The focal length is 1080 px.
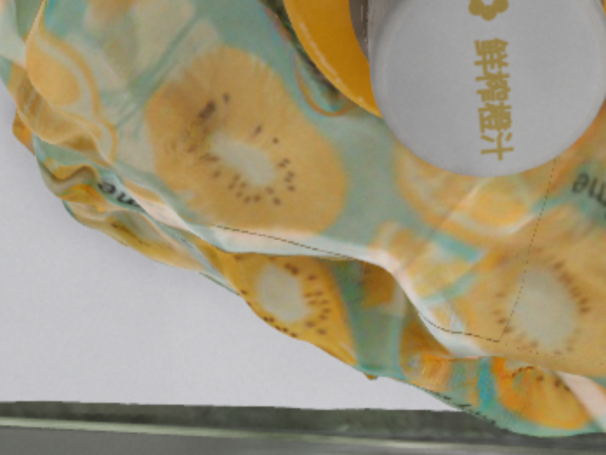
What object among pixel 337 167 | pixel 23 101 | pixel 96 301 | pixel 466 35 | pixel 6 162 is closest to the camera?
pixel 466 35

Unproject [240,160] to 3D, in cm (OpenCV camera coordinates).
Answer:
(-1.4, -1.5, 24.5)

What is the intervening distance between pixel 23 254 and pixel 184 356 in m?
0.06

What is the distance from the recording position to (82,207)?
311 millimetres

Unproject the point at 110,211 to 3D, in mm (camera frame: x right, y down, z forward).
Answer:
(-54, -5, 307)

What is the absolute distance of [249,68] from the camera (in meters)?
0.23

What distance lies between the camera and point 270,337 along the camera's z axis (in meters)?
0.36

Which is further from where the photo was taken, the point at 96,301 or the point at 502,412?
the point at 96,301

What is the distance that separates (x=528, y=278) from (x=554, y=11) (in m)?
0.13

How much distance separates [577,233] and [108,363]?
0.18 meters

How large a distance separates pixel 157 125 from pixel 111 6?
2.7cm

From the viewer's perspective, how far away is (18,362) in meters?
0.37

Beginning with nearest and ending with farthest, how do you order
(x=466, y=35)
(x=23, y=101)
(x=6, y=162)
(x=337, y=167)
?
(x=466, y=35) < (x=337, y=167) < (x=23, y=101) < (x=6, y=162)

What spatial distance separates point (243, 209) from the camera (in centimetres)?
25.2

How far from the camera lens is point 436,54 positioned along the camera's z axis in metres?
0.13

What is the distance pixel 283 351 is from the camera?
360 mm

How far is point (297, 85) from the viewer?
22.5 centimetres

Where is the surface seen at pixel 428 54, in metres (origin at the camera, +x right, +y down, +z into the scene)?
(0.015, -0.021, 0.130)

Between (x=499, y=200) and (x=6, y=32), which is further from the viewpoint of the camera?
(x=6, y=32)

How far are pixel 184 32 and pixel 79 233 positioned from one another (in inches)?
4.76

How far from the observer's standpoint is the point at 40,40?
23.1 cm

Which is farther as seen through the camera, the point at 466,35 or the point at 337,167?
the point at 337,167

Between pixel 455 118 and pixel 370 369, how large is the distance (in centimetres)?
14.6
